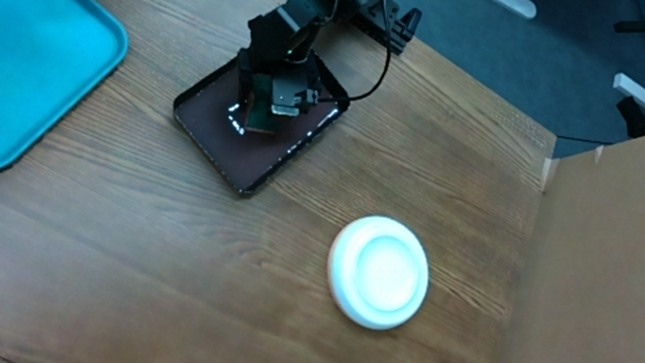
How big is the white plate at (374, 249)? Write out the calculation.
Physical size ≈ 17.8 cm
Edge pixels: (379, 217), (379, 328)
Apparent size = 328 - 217 = 111 px
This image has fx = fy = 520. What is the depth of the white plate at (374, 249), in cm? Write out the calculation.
Depth = focal length × physical size / apparent size = 520 × 17.8 / 111 = 83.4 cm
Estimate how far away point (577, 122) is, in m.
2.246
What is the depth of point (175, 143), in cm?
81.6
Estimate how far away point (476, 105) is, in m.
1.073
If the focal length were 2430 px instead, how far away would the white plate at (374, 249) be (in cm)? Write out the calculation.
Depth = focal length × physical size / apparent size = 2430 × 17.8 / 111 = 389.7 cm
